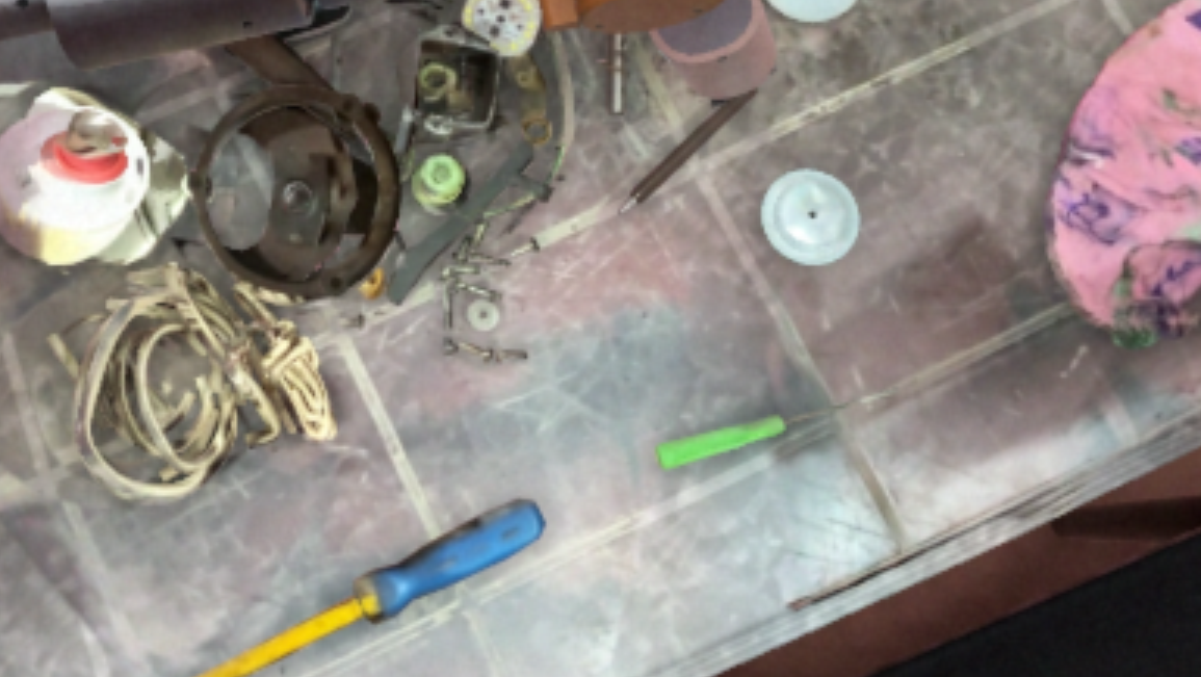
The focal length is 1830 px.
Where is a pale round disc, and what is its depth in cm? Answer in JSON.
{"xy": [818, 232], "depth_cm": 94.3}
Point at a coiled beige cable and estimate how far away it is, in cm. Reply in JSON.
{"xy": [201, 310], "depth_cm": 90.1}
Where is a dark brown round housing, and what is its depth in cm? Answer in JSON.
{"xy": [291, 263], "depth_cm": 92.0}
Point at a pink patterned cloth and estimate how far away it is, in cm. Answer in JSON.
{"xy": [1152, 173], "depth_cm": 93.7}
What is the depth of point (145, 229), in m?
0.940
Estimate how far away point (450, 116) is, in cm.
94.9
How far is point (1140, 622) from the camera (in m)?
1.217
